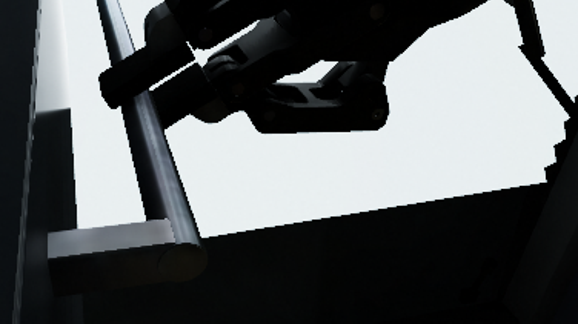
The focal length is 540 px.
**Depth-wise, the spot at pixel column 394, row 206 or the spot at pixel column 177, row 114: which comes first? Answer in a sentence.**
Depth-wise, of the spot at pixel column 394, row 206 and the spot at pixel column 177, row 114, the nearer is the spot at pixel column 177, row 114.

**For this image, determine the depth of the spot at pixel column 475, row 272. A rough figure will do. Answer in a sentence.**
The scene depth at the spot at pixel column 475, row 272 is 125 centimetres.

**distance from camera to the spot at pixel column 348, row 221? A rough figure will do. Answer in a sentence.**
The z-distance from the camera to the spot at pixel column 348, row 221 is 106 centimetres.

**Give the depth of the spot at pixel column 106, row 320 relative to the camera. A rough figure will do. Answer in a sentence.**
The z-distance from the camera to the spot at pixel column 106, row 320 is 96 centimetres.

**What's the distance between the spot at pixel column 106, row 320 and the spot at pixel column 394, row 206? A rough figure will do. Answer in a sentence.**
The Euclidean distance from the spot at pixel column 106, row 320 to the spot at pixel column 394, row 206 measures 58 centimetres.

